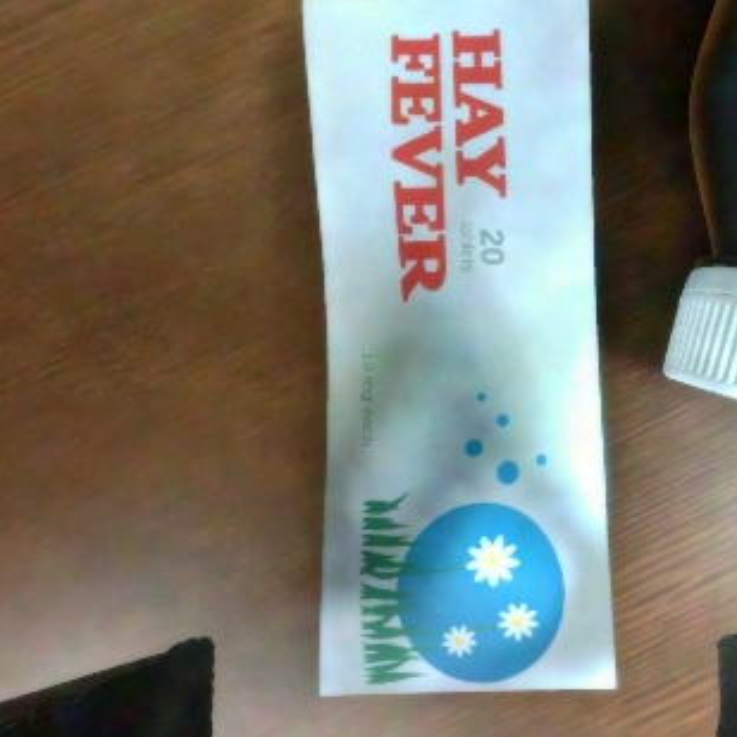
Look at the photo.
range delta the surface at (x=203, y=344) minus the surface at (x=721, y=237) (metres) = 0.052
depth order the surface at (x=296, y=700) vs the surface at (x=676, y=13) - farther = surface at (x=296, y=700)
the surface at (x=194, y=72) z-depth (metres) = 0.113
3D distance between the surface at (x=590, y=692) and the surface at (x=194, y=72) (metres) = 0.163
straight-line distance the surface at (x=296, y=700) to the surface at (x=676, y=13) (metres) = 0.174
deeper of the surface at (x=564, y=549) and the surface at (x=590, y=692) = surface at (x=590, y=692)
